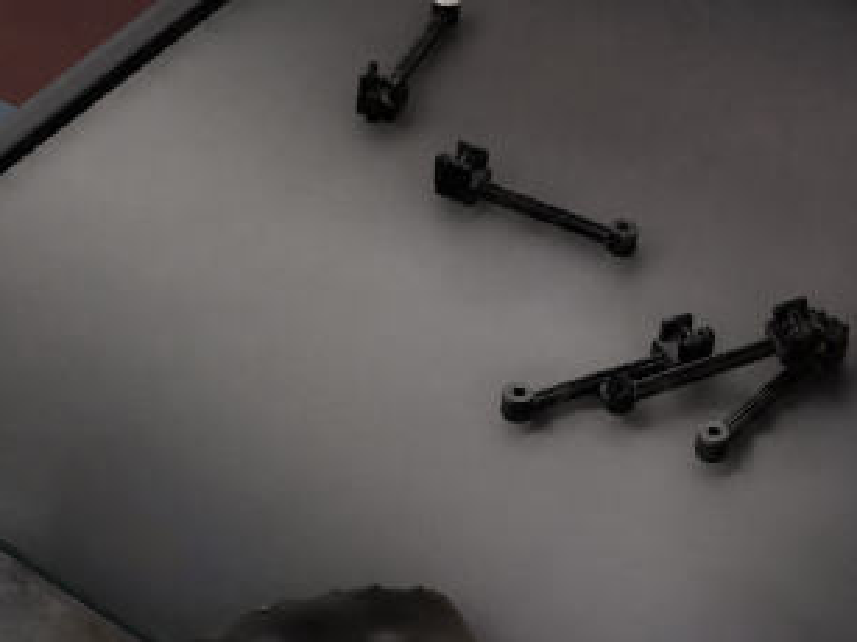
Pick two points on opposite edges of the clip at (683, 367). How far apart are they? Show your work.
Actual size ≈ 5.0 cm
Endpoints: (603, 394), (828, 319)
Size in pixels = sqrt((828 - 603)^2 + (394 - 319)^2) = 237 px
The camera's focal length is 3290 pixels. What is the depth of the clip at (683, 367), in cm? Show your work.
Depth = focal length * actual size / size in pixels = 3290 * 5.0 / 237 = 69.4 cm
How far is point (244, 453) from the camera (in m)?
0.682
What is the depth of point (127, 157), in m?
0.756
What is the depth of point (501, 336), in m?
0.713
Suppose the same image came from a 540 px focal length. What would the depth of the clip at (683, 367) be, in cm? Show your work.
Depth = focal length * actual size / size in pixels = 540 * 5.0 / 237 = 11.4 cm
